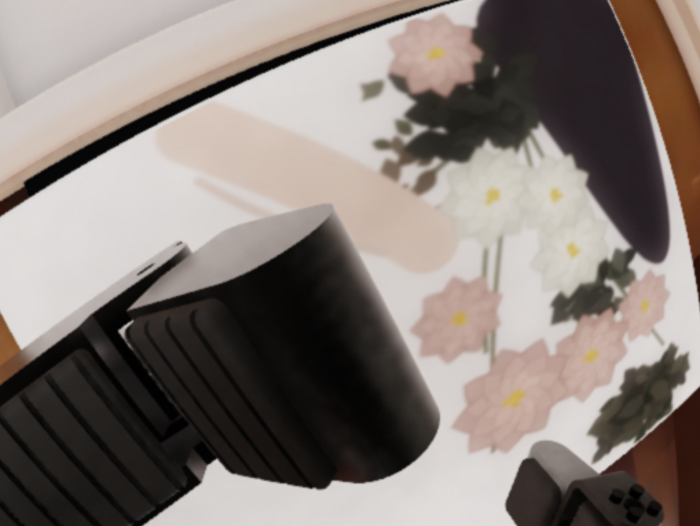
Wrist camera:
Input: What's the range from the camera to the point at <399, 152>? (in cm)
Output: around 14.9 centimetres
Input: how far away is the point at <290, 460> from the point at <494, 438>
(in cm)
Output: around 15.0 centimetres
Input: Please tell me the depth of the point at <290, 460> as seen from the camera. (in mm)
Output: around 41 millimetres
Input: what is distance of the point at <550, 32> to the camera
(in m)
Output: around 0.158 metres
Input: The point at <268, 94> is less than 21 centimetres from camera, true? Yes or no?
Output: yes
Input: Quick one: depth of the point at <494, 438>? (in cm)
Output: around 17.0 centimetres
